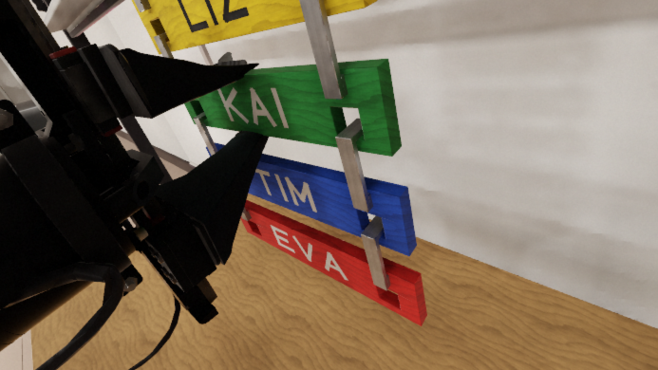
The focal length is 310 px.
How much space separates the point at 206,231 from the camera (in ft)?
0.426

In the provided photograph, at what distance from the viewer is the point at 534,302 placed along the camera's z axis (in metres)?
0.278

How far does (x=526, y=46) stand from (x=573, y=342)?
0.364m

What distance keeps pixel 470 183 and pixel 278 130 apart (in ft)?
1.870

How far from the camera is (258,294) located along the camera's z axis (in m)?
0.333

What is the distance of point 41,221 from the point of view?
8.3cm

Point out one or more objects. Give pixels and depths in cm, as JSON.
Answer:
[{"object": "red slat", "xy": [363, 268], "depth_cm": 19.0}, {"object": "green slat", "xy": [316, 89], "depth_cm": 12.5}, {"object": "blue slat", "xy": [329, 207], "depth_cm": 17.3}]

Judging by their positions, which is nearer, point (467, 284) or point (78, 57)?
point (78, 57)

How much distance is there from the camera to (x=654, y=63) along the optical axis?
39.1cm

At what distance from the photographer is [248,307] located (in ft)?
1.058

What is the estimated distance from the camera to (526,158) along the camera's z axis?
55.1 cm

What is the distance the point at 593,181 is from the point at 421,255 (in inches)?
13.68

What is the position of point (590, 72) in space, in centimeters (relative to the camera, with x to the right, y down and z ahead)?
(31.4, -14.4, 42.9)

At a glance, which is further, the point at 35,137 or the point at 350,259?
the point at 350,259

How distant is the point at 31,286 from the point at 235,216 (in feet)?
0.254

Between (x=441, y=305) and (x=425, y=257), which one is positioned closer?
(x=441, y=305)

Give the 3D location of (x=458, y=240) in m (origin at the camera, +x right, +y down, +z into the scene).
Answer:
(0.276, 0.118, 0.775)

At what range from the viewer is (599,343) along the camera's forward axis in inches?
9.80
